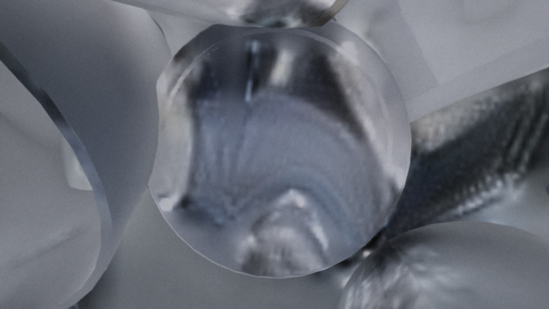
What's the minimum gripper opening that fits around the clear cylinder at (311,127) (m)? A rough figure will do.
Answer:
0.07 m
